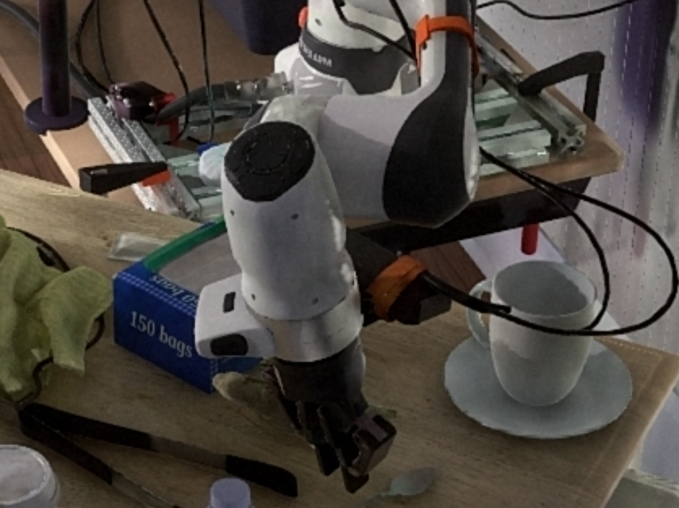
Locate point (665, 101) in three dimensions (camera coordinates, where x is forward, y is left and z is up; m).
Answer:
(3.120, -0.471, 0.221)

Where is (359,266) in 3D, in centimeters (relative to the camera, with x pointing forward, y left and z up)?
(170.2, -1.6, -1.0)

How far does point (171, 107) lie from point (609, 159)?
51.5 centimetres

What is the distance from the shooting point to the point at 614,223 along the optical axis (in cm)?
334.6

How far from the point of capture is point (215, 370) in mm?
1961

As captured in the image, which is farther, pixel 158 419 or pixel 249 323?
pixel 158 419

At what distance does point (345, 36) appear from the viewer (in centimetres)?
231.8

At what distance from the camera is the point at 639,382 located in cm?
200.3

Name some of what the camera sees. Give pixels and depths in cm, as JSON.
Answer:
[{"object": "metal spoon", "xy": [423, 477], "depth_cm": 187.5}]

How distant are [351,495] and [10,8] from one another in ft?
3.619

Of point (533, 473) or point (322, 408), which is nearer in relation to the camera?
point (322, 408)

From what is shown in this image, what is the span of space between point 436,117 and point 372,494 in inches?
16.08

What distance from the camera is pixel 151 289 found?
1.971 meters

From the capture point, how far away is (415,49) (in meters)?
1.714

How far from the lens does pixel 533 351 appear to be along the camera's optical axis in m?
1.906

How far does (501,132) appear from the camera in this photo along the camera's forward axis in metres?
2.463

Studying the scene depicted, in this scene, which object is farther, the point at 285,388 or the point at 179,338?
the point at 179,338

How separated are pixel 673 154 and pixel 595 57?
0.617 m
